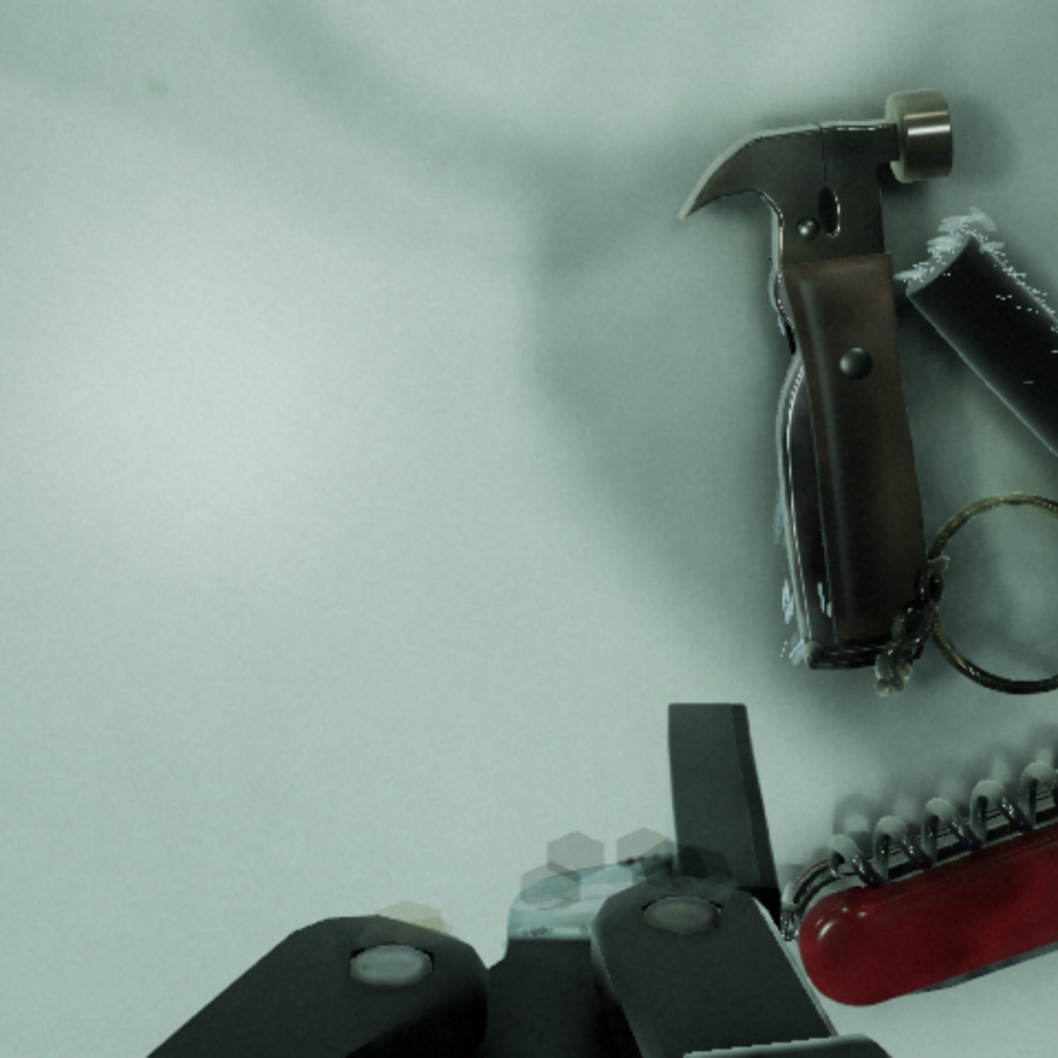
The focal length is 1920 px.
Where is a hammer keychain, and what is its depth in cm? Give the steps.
Pixel: (825, 214)
Opposite edges: (811, 122), (970, 678)
Size in the image = sqrt((970 - 811)^2 + (678 - 122)^2) = 578 px
True size: about 7.1 cm
Depth = focal length * true size / size in the image = 1920 * 7.1 / 578 = 23.6 cm
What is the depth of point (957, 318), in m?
0.231
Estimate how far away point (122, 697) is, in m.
0.248
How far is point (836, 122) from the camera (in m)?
0.228
